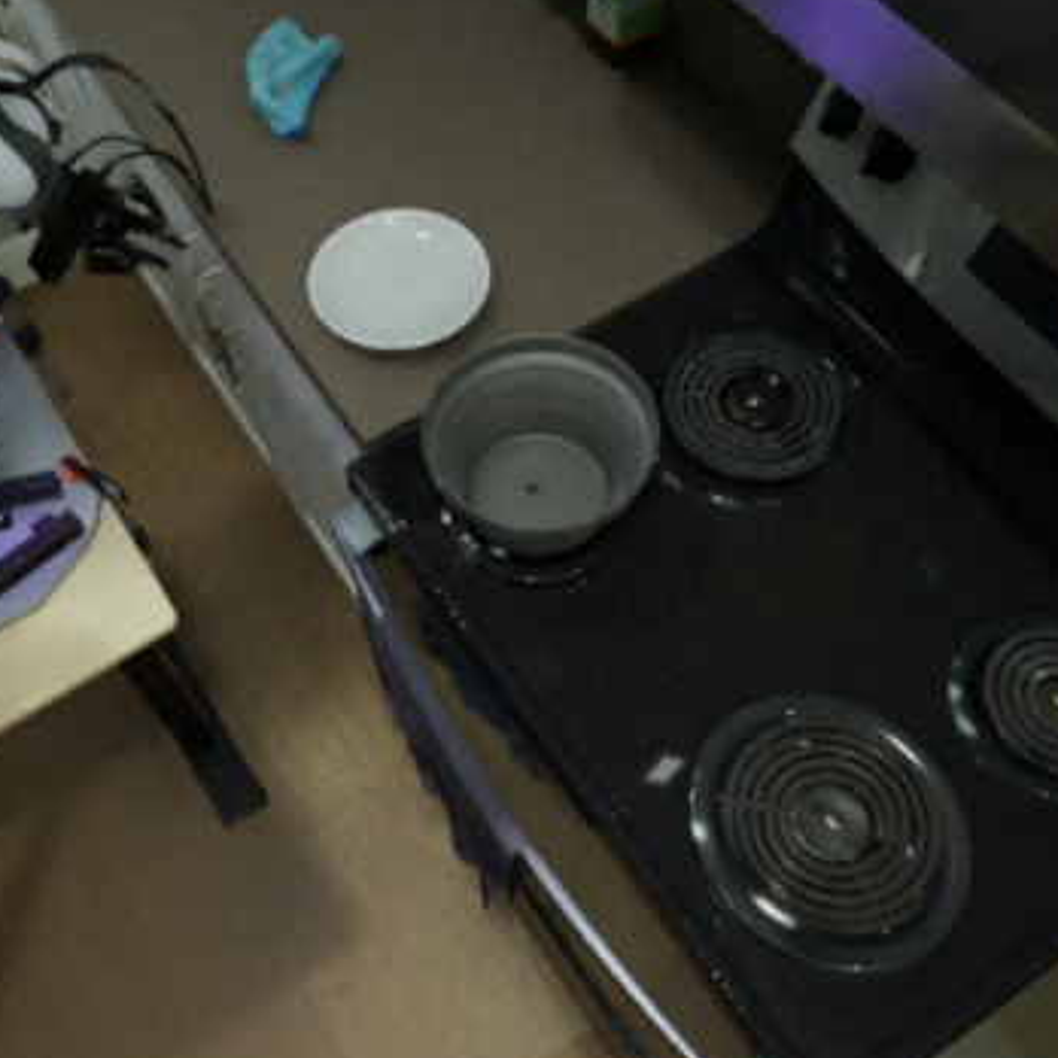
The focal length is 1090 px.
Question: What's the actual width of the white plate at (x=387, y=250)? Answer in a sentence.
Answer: The real width of the white plate at (x=387, y=250) is roughly 20 cm.

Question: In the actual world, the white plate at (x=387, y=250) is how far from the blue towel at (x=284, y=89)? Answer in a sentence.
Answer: The estimated distance from the blue towel at (x=284, y=89) to the white plate at (x=387, y=250) is 29 cm.

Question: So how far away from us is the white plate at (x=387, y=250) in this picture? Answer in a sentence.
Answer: The distance from the camera to the white plate at (x=387, y=250) comes out to 125 cm.

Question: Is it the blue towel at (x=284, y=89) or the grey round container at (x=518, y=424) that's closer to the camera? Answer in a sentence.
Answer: Out of the blue towel at (x=284, y=89) and the grey round container at (x=518, y=424), closest to the camera is the grey round container.

